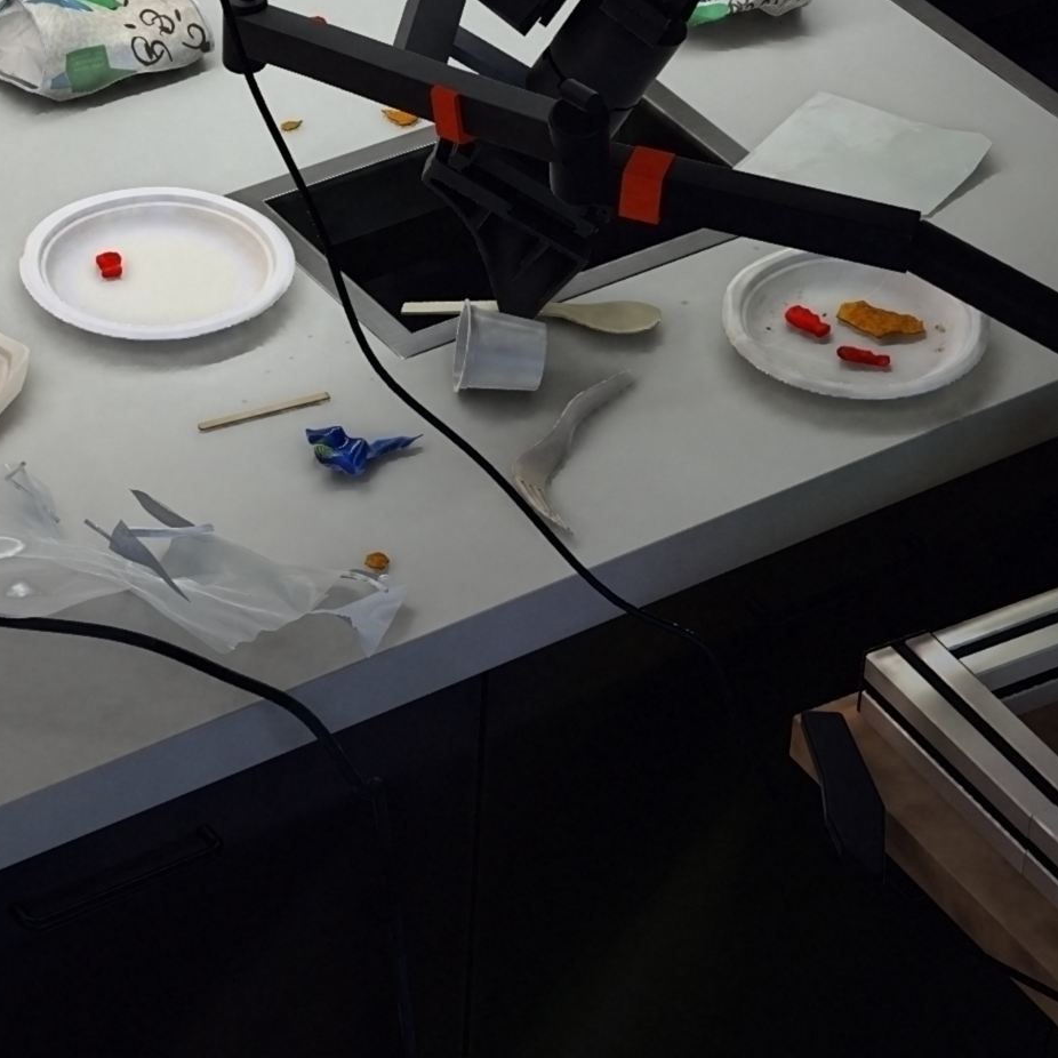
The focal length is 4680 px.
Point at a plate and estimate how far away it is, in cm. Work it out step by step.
Position in the image: (216, 262)
Edges: (19, 263), (294, 263)
Size in the image = 294 − 19 = 275 px
Physical size ≈ 15.2 cm
Depth = focal length × physical size ÷ size in the image = 4680 × 15.2 ÷ 275 = 258.7 cm
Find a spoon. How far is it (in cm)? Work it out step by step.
Position in the image: (631, 322)
Edges: (559, 317), (661, 317)
Size in the image = 661 − 559 = 102 px
Physical size ≈ 5.6 cm
Depth = focal length × physical size ÷ size in the image = 4680 × 5.6 ÷ 102 = 256.9 cm
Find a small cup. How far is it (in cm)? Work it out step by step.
Position in the image: (519, 351)
Edges: (496, 388), (504, 314)
Size in the image = √((504 − 496)² + (388 − 314)²) = 74 px
Physical size ≈ 4.0 cm
Depth = focal length × physical size ÷ size in the image = 4680 × 4.0 ÷ 74 = 253.0 cm
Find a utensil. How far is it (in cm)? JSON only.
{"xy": [527, 469], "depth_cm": 247.2}
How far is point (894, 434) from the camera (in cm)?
252.2
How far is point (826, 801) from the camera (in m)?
2.33
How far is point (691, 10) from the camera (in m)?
2.42
